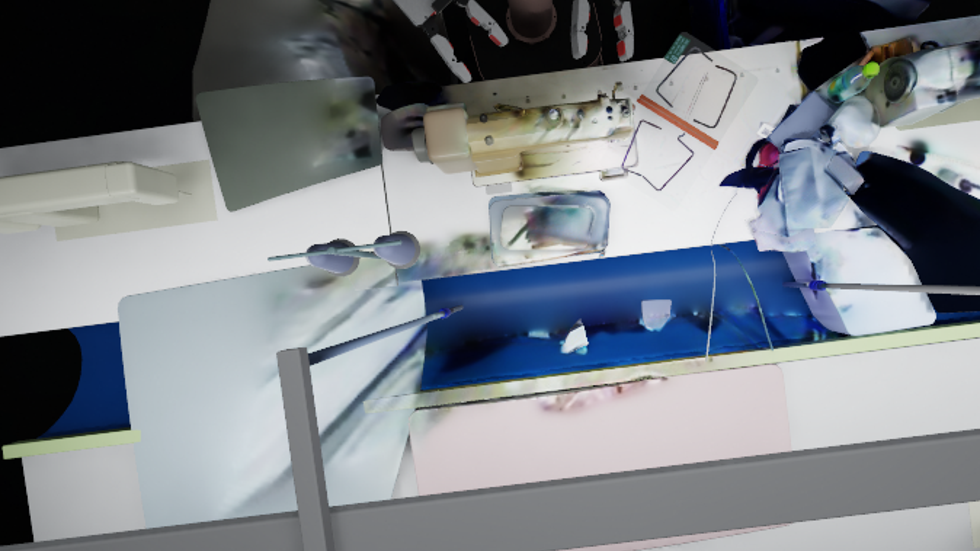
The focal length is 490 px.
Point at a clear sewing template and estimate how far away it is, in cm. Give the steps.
Pixel: (688, 140)
Opposite edges: (635, 188), (721, 54)
Apparent size = √((721 - 635)² + (188 - 54)²) = 159 px
Real size ≈ 44.6 cm
Distance from the camera = focal length · real size / apparent size = 490 · 44.6 / 159 = 137.4 cm
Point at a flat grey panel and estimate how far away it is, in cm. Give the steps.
Pixel: (284, 127)
Opposite edges: (209, 152), (379, 130)
Apparent size = √((379 - 209)² + (152 - 130)²) = 171 px
Real size ≈ 49.1 cm
Distance from the camera = focal length · real size / apparent size = 490 · 49.1 / 171 = 140.7 cm
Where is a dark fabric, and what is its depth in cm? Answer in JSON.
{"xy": [938, 243], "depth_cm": 131.7}
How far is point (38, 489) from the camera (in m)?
1.453
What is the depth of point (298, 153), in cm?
136.7
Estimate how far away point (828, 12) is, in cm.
145.8
